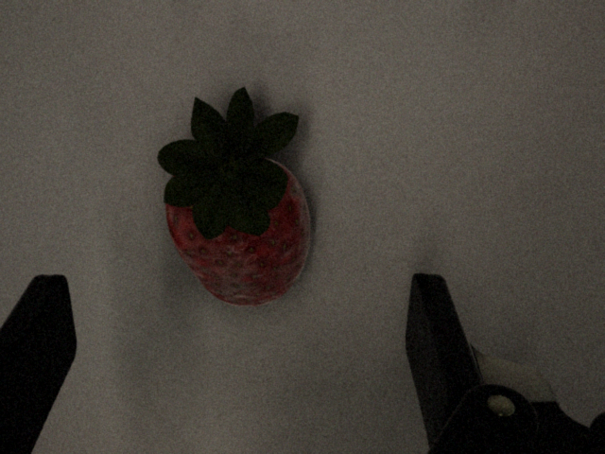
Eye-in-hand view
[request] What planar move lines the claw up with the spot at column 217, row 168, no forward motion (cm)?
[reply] left: 0.9 centimetres / up: 1.7 centimetres
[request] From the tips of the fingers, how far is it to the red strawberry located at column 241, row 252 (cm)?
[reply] 3.3 centimetres
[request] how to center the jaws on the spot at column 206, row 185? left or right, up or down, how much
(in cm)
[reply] left: 1.2 centimetres / up: 1.3 centimetres
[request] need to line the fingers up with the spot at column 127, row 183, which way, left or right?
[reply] left
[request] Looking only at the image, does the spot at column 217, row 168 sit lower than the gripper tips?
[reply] no
